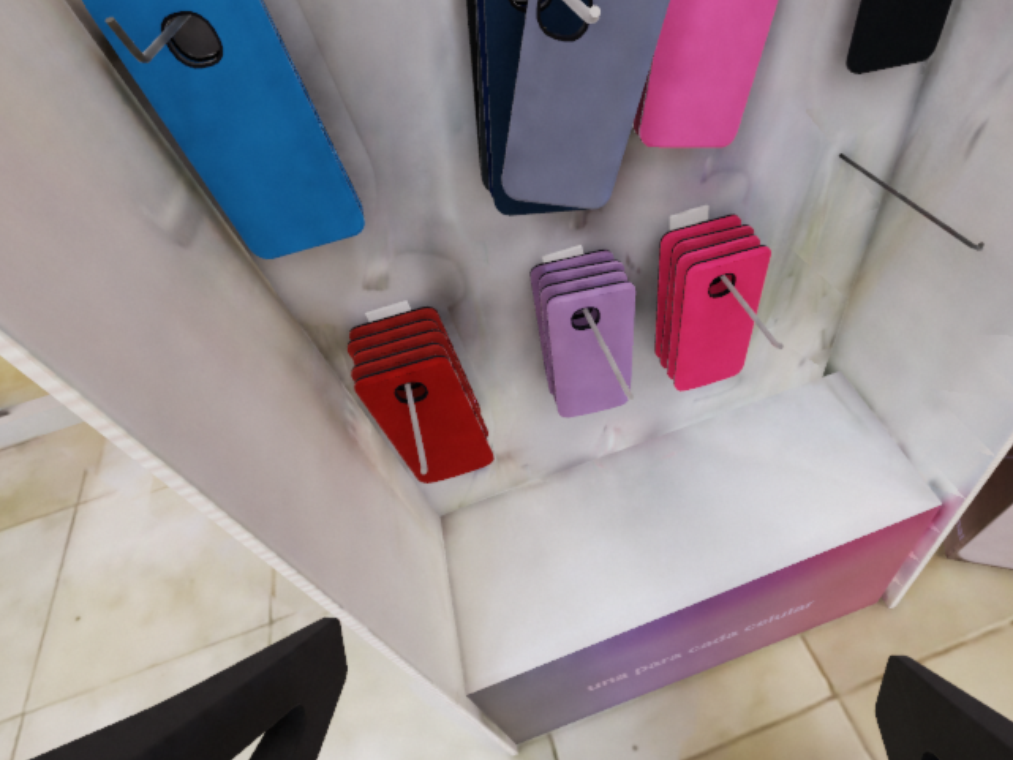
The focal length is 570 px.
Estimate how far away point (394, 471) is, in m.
0.599
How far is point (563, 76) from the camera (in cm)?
28.0
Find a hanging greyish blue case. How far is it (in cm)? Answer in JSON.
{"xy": [594, 101], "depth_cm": 29.2}
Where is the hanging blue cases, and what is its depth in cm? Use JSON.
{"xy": [296, 176], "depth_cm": 34.3}
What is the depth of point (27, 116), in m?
0.233
